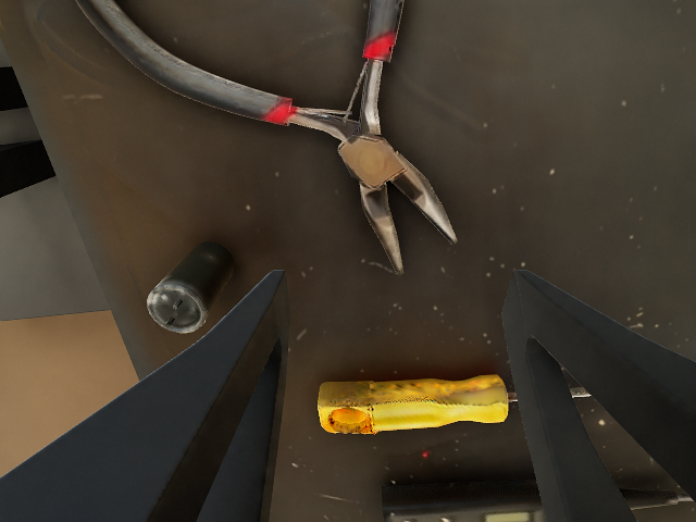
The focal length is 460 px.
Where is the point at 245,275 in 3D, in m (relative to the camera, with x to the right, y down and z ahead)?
(-0.034, 0.005, 0.150)

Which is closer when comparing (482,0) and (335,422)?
(482,0)

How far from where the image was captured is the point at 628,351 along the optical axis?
0.208ft

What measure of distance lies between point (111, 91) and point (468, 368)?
142 mm

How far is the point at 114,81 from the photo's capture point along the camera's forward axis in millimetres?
127

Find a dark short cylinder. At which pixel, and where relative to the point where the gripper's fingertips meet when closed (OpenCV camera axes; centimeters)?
(181, 311), offset (-5.5, 0.6, 1.6)

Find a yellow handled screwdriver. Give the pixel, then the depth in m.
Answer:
(388, 411), 0.154 m

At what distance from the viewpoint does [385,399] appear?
15.4 centimetres

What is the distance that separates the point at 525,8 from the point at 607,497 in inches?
4.39

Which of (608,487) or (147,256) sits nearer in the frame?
(608,487)

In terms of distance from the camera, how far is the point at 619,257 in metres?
0.14

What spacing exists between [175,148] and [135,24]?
0.03 m

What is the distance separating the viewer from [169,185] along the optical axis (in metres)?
0.14

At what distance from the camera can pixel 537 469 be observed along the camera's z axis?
3.50 inches

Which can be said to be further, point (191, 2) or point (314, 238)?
point (314, 238)

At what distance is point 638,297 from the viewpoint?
148 mm

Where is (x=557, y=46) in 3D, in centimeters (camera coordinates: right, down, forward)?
(5.5, -5.6, 12.0)

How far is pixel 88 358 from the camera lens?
1.10m

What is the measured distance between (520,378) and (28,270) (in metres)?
0.84
